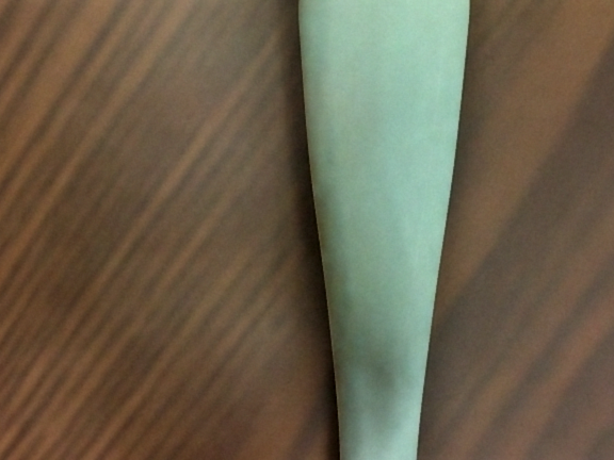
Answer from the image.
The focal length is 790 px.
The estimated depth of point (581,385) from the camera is 12.7 centimetres.
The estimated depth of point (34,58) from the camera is 11.4 centimetres.
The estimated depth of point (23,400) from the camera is 13.2 centimetres.
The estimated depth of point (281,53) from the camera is 11.2 centimetres.
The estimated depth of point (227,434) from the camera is 13.2 centimetres.
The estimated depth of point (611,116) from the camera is 11.3 centimetres.
